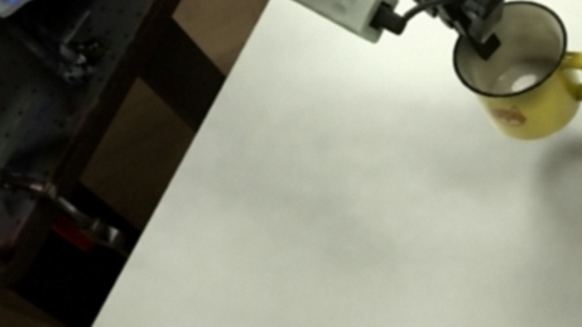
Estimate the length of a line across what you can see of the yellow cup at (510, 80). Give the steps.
Physical size ≈ 9.1 cm
Endpoints: (479, 104), (566, 40)
Size in pixels = √((566 - 479)² + (104 - 40)²) = 108 px
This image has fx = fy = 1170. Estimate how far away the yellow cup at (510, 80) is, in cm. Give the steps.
Depth = focal length · physical size / size in pixels = 1170 · 9.1 / 108 = 98.6 cm
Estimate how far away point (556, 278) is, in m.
0.984
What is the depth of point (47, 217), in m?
1.246
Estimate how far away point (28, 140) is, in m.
1.294
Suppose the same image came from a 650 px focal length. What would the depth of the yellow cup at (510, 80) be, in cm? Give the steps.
Depth = focal length · physical size / size in pixels = 650 · 9.1 / 108 = 54.8 cm
